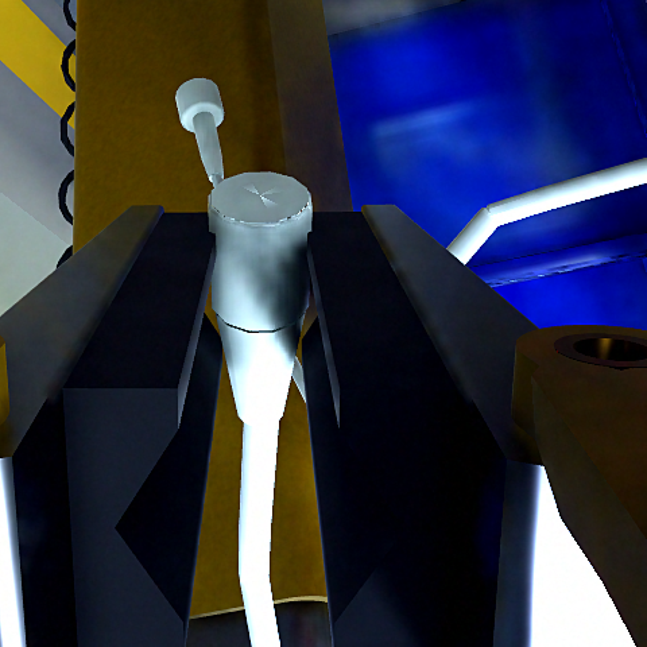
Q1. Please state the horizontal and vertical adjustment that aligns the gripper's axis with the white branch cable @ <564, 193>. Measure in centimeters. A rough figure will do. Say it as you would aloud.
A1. Six centimetres to the right and zero centimetres up.

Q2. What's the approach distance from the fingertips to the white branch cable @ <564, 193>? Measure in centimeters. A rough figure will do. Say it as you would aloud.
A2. Seven centimetres.

